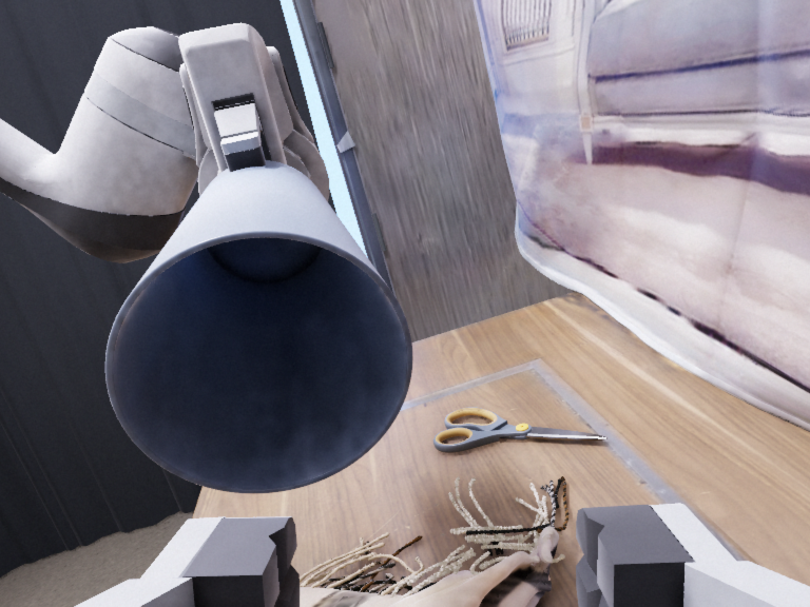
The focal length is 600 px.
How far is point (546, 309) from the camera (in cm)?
100.3
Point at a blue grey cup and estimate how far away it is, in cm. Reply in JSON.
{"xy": [284, 324], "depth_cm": 29.4}
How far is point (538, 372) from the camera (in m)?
0.801
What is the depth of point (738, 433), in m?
0.578
